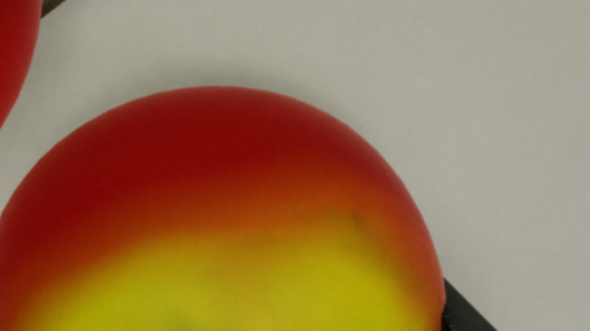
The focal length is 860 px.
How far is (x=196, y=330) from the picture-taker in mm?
106

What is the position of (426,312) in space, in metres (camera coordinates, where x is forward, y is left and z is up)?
(0.124, -0.019, -0.021)

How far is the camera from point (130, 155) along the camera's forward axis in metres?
0.115

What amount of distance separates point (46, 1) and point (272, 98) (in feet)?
0.129

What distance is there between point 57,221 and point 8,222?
13 mm

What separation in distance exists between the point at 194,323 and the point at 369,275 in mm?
24

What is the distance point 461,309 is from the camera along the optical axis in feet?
0.429

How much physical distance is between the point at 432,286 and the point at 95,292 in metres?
0.049

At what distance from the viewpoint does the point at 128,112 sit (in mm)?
124

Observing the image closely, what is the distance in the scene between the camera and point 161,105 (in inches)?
4.85

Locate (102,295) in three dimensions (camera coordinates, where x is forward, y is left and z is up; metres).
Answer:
(0.106, 0.024, -0.016)

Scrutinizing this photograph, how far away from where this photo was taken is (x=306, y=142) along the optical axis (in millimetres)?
120

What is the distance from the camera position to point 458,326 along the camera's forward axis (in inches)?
4.96

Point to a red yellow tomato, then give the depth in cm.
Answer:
[233, 264], 10.7 cm

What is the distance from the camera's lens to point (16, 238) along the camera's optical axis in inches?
4.61
